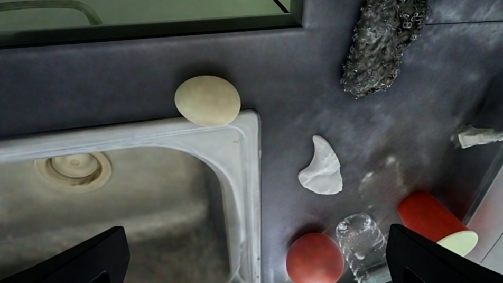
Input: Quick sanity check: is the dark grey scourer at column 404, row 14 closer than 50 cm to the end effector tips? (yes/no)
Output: Yes.
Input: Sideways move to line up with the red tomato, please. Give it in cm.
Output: right by 6.1
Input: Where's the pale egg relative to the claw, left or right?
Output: left
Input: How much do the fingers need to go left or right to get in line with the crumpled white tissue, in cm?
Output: right by 7.5
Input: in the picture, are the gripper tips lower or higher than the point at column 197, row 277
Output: Higher.
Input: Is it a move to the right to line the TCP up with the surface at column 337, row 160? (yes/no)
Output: Yes.
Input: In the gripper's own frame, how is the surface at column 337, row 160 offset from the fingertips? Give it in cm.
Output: right by 8.4; down by 9.6; forward by 24.4
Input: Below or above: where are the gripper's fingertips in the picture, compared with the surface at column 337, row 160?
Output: Below.
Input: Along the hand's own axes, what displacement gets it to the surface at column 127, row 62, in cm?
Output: left by 11.0; up by 2.6; forward by 18.5
